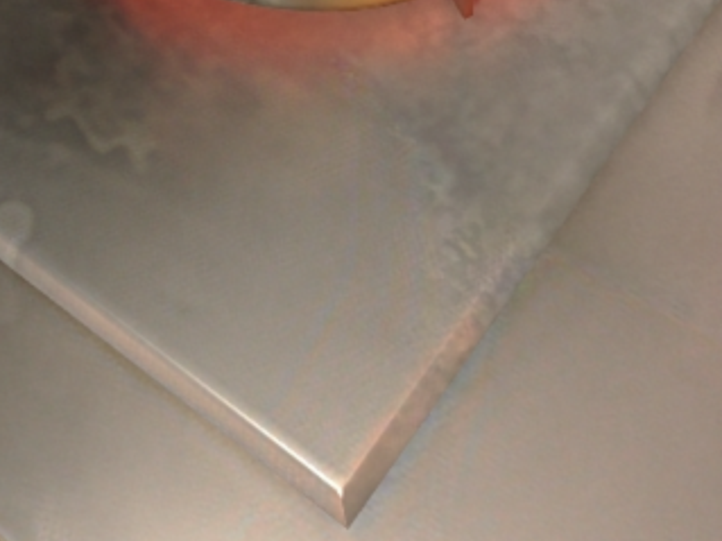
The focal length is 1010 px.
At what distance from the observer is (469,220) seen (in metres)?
0.365

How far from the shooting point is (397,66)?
1.257ft

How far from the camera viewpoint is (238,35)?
39.4 centimetres

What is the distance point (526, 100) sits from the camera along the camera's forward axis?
374 millimetres

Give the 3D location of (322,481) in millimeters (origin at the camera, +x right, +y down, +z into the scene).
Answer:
(-13, 71, 349)

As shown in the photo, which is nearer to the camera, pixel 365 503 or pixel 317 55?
pixel 365 503

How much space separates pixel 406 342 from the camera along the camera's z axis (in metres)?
0.356

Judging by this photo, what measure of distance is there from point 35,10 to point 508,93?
0.634 feet

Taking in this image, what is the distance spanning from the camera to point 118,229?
0.379m

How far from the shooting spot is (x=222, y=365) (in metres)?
0.362

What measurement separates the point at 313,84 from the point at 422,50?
0.044m

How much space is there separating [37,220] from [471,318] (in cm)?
16.6

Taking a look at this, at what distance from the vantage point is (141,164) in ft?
1.261

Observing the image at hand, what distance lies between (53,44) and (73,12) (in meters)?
0.015

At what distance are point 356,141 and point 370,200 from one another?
2.4 cm

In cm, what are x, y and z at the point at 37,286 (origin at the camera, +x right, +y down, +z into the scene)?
(-12.1, 0.5, 38.4)

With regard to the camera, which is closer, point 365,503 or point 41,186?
point 365,503

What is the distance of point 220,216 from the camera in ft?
1.233

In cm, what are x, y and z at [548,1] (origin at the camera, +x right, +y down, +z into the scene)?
(7.3, -10.5, 38.3)

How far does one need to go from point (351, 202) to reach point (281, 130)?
1.58 inches
